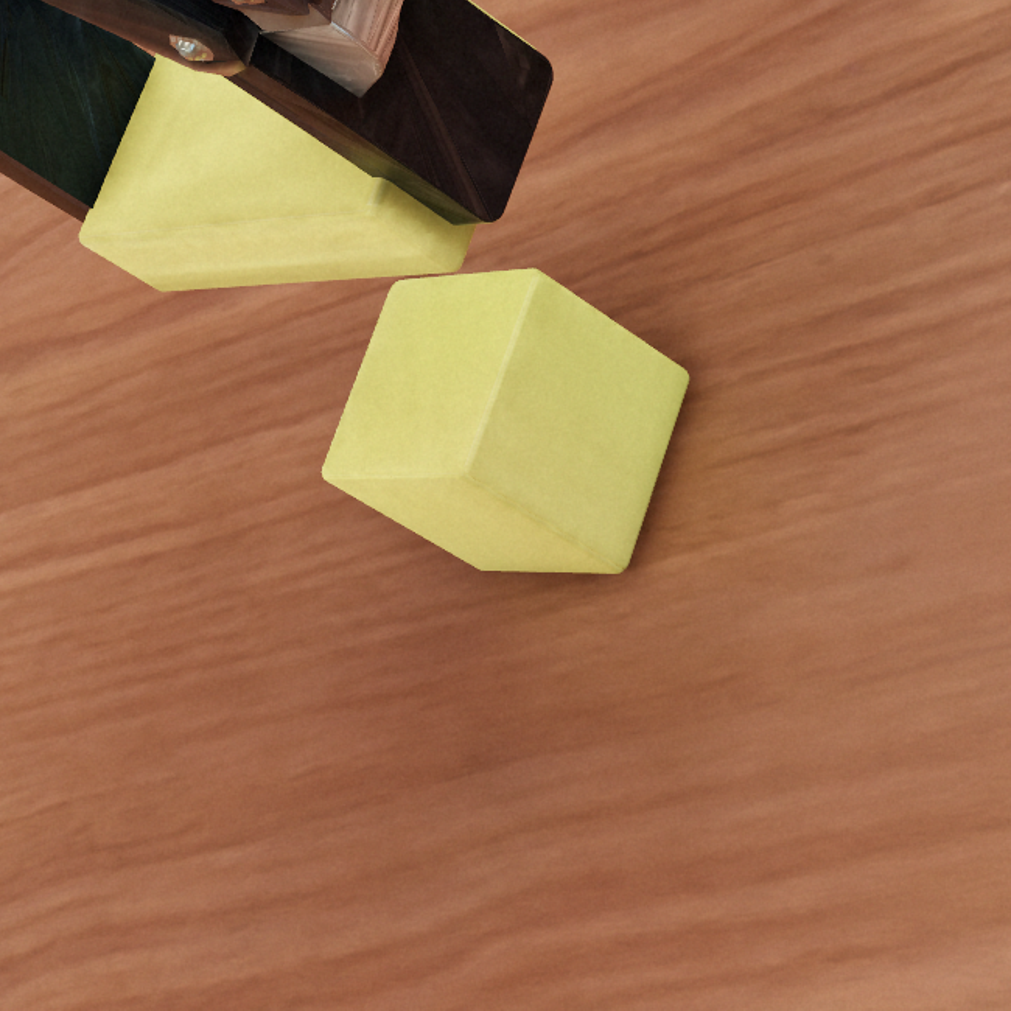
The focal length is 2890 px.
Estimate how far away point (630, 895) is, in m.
0.337
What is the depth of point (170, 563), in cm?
43.8
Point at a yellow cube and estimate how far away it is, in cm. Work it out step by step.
Position in the image: (538, 481)
Endpoints: (362, 364), (657, 476)
Span in pixels = sqrt((657 - 362)**2 + (476 - 364)**2) = 316 px
Physical span ~ 4.0 cm
Depth = focal length * physical span / span in pixels = 2890 * 4.0 / 316 = 36.6 cm
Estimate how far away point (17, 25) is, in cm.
35.3
